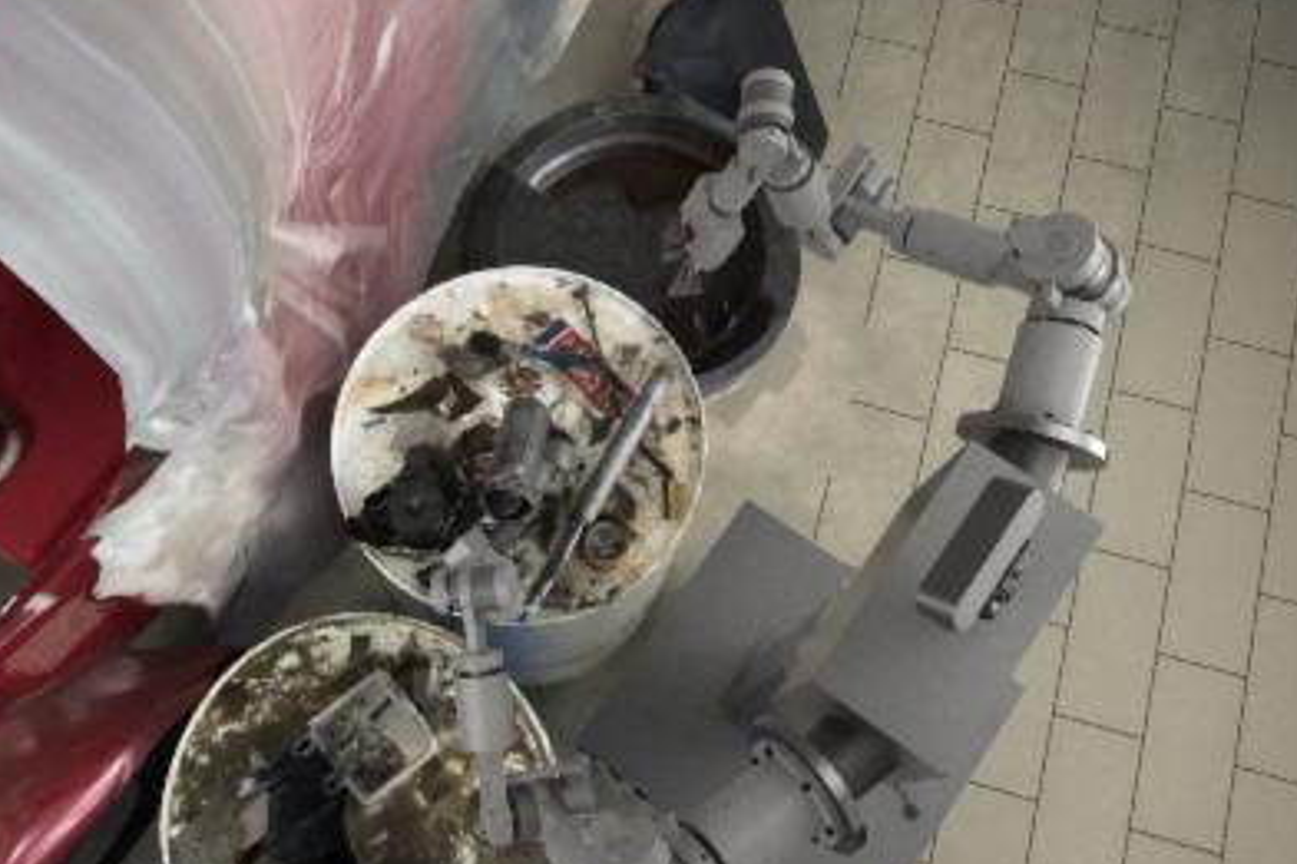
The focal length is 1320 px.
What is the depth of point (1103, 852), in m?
2.710
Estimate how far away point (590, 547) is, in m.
2.035
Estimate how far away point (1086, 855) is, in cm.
271.0
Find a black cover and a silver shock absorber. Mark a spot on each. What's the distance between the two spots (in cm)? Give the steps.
Black cover: at (438, 488), depth ≈ 201.8 cm
Silver shock absorber: at (613, 468), depth ≈ 204.9 cm
Offset across the image ≈ 27.2 cm
Depth offset = 204.9 − 201.8 = 3.1 cm
Straight-line distance = √(offset across the image² + depth offset²) = √(27.2² + 3.1²) = 27.4 cm
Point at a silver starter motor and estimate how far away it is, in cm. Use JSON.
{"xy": [517, 484], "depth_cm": 193.2}
